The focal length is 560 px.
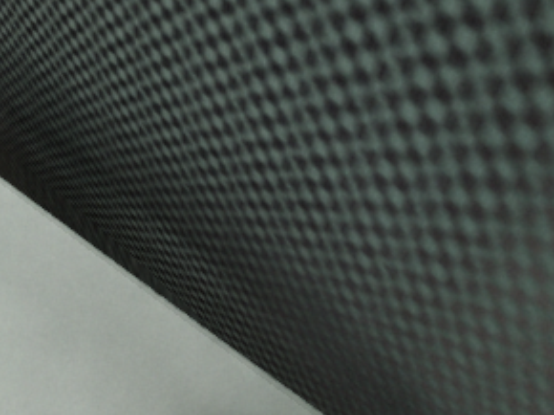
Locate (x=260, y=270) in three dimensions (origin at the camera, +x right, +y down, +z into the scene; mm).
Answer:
(-3, 14, 121)

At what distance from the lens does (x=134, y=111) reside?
121 mm

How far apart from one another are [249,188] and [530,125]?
0.194 feet

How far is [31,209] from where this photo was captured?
11.3 cm

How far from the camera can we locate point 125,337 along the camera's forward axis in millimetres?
101

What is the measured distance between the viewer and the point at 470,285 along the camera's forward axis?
77 millimetres

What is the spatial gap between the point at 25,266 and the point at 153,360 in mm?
35

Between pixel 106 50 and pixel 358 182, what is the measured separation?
6.4cm

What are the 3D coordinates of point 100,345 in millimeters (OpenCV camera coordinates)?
(-34, 26, 101)

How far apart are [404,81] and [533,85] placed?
0.058ft

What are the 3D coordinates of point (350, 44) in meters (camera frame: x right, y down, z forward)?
(0.010, -0.022, 0.073)

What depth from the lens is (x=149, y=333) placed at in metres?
0.101

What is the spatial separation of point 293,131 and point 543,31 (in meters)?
0.045

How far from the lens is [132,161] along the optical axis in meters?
0.135

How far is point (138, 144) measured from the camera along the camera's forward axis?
129mm

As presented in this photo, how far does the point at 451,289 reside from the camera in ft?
0.263

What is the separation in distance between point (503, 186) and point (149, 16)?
6.8 centimetres

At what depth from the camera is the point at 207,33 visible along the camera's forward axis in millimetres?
91
